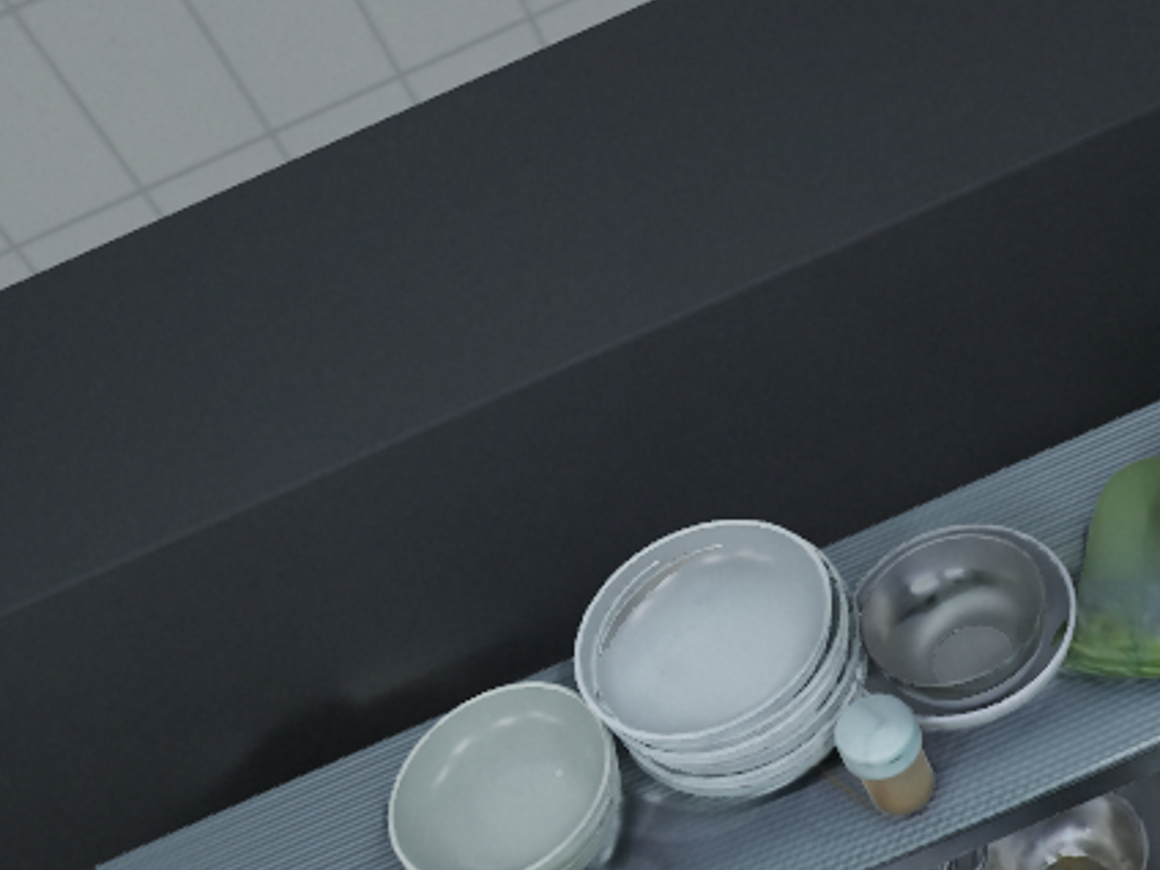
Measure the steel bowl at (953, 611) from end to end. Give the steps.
True size ~ 13.1 cm
Edges: (893, 683), (1024, 552)
Size in the image = sqrt((1024 - 893)**2 + (683 - 552)**2) = 185 px
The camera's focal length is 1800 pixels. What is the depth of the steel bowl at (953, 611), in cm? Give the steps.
Depth = focal length * true size / size in the image = 1800 * 13.1 / 185 = 127.5 cm
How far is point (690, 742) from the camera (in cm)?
117.4
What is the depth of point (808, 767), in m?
1.21
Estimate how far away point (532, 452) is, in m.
2.39
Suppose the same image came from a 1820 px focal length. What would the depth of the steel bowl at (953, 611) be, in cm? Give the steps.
Depth = focal length * true size / size in the image = 1820 * 13.1 / 185 = 128.9 cm
